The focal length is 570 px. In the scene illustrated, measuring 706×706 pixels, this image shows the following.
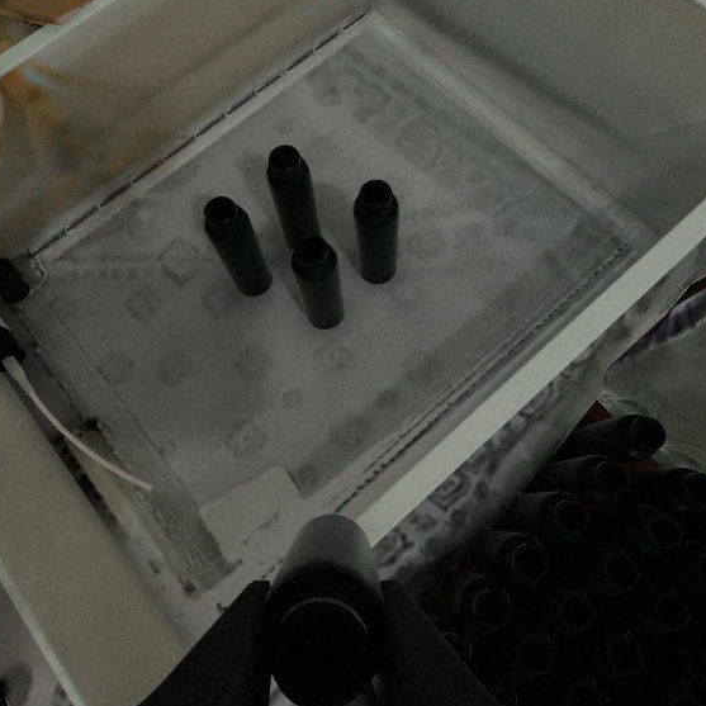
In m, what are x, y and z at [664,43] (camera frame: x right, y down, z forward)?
(0.124, -0.123, 0.230)

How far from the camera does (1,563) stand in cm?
16.2

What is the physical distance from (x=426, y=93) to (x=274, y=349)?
0.544 ft

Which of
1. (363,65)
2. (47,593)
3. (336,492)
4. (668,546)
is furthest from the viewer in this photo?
(363,65)

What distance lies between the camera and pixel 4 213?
0.873ft

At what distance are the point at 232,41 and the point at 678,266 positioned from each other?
0.25 meters

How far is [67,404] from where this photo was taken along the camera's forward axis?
26.5 centimetres

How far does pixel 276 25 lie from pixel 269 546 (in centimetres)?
26.1

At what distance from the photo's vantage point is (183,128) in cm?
30.5

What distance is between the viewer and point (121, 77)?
25.6 cm

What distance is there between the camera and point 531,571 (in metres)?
0.21

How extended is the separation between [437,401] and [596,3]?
7.11 inches

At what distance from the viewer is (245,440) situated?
0.844 ft

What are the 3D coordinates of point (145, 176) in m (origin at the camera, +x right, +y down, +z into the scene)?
(-0.112, -0.095, 0.303)

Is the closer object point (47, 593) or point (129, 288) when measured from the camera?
point (47, 593)

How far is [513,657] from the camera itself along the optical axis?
199 millimetres

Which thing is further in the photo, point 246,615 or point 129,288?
point 129,288
